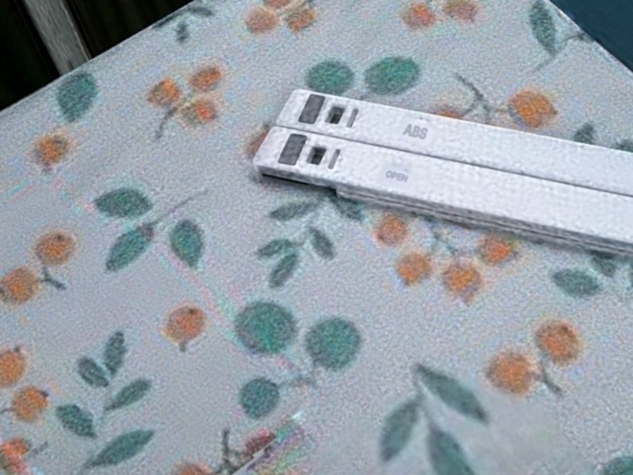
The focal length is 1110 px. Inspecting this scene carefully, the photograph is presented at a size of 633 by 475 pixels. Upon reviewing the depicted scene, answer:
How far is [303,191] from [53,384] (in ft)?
0.57

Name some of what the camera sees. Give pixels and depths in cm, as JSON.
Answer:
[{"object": "white long box", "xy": [382, 164], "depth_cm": 61.9}]

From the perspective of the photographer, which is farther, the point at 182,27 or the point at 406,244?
the point at 182,27

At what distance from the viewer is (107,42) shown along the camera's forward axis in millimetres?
1291

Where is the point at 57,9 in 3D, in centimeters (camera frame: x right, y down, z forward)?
(-29.3, -25.9, 126.7)

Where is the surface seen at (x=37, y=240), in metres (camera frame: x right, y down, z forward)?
(-0.160, 0.001, 0.646)

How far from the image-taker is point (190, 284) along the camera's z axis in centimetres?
61.2

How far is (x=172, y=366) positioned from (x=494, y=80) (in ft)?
0.84

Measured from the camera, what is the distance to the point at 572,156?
602mm

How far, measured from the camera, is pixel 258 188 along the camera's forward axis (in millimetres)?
644

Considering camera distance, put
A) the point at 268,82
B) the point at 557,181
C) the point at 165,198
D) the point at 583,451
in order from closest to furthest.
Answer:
the point at 583,451 < the point at 557,181 < the point at 165,198 < the point at 268,82

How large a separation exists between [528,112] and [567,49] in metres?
0.06

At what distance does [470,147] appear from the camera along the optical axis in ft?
2.02

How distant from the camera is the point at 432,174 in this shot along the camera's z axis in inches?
23.99

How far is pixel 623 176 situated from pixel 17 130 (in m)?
0.37

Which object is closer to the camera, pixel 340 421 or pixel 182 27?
pixel 340 421

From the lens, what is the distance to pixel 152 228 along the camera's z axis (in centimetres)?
63.9

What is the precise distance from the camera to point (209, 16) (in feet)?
2.41
